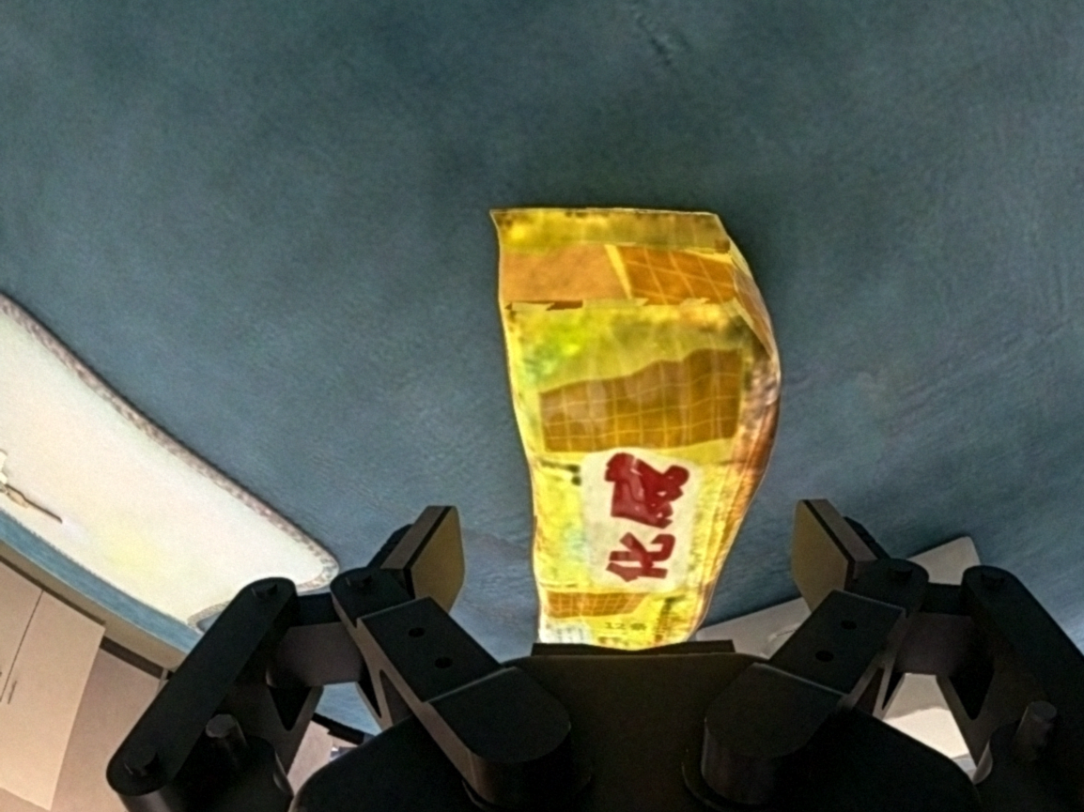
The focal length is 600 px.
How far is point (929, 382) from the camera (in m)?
0.17
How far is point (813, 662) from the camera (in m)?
0.07
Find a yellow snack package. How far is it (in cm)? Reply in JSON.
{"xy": [627, 360], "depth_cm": 11.8}
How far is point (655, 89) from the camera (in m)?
0.11
